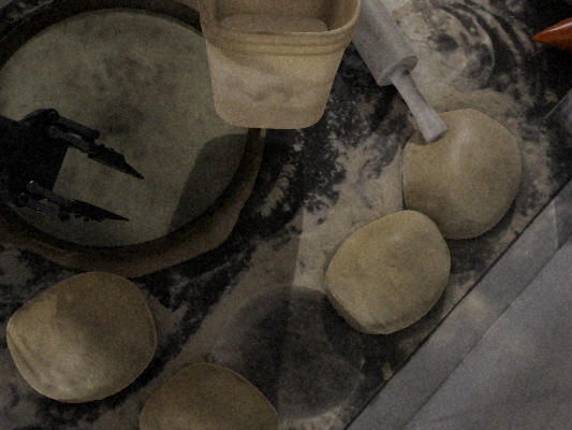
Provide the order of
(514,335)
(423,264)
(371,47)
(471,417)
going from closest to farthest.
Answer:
(471,417) → (514,335) → (423,264) → (371,47)

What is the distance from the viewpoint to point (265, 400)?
33.59 inches

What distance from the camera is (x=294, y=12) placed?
0.916 metres

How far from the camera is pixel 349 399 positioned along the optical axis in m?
0.899

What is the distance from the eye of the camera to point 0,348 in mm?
897

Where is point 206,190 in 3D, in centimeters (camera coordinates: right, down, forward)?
(-11.0, -3.3, 97.6)

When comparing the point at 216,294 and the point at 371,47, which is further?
the point at 371,47

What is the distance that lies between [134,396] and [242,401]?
148 millimetres

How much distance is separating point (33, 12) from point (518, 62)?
29.15 inches

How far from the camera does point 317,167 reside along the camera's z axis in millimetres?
1005

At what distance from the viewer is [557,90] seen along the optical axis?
1.067m

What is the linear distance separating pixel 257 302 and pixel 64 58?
460 millimetres

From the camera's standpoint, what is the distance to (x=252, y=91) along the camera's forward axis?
0.825m

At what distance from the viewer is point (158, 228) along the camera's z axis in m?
0.955

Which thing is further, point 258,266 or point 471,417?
point 258,266

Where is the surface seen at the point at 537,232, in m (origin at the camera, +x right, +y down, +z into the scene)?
(0.349, 0.025, 0.988)

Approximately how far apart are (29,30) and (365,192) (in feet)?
1.800

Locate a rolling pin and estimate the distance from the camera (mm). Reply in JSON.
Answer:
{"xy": [400, 59], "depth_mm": 993}
